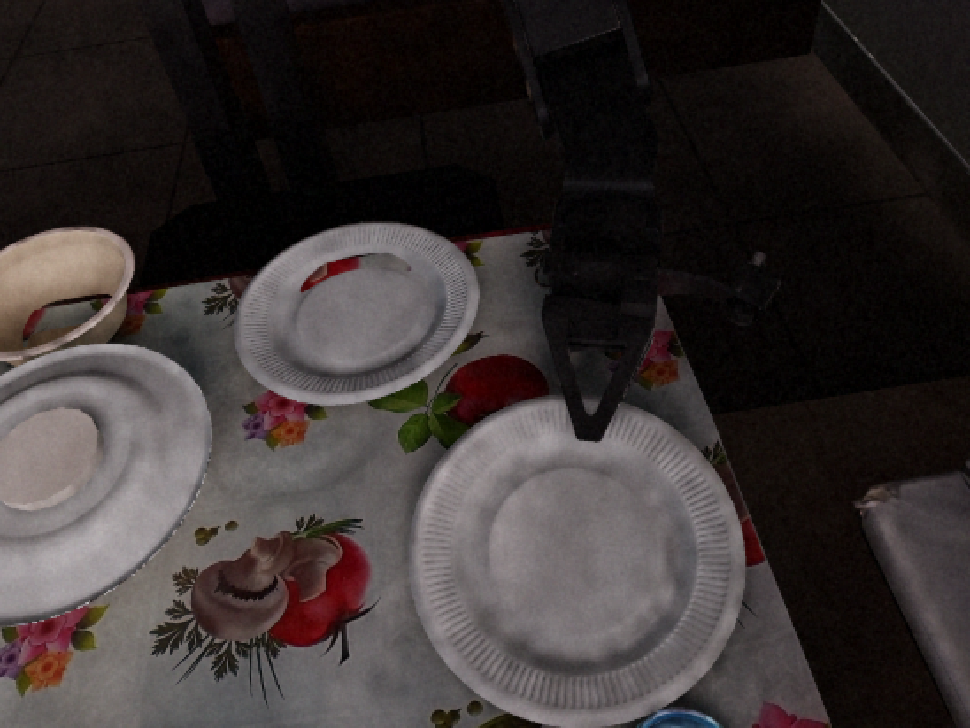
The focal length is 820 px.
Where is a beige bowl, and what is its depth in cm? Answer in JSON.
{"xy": [76, 261], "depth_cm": 65.6}
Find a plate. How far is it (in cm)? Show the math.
Location: (629, 592)
Edges: (408, 561), (744, 561)
Size in the image = 744 - 408 = 336 px
Physical size ≈ 18.1 cm
Distance from the camera = focal length · physical size / size in the image = 820 · 18.1 / 336 = 44.2 cm
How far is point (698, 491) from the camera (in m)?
0.460
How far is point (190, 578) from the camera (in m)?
0.483
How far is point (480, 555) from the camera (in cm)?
46.5
